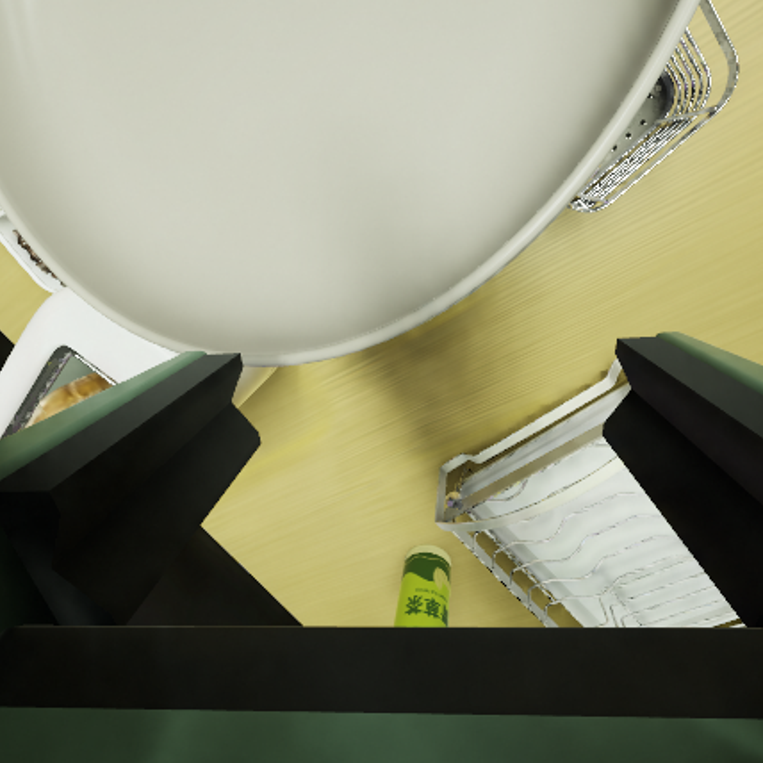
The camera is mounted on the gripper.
Question: Give the two-axis move, ignoring depth, that centers the gripper on the green label drink bottle @ (416, 603). No need to be exact.
Answer: Left by 0.01 m / down by 0.36 m.

Question: What is the up/down distance the TCP must travel in the tool frame to align with the wire dish rack @ (615, 466)? No need to be exact.
Answer: Down by 0.13 m.

Question: The wire cutlery basket @ (646, 118) — how much sideways and how much up or down to line up? No need to be exact.
Answer: Right by 0.15 m / up by 0.10 m.

Question: Should the hand be moved left or right to match up with the wire dish rack @ (615, 466)?
Answer: Right.

Question: Left/right offset of point (314, 223) with respect to the end effector? No need to be exact.
Answer: Left by 0.04 m.

Question: How far does the arm still need to advance before the fingertips are even with the green label drink bottle @ (416, 603)? No need to be exact.
Answer: 0.25 m.

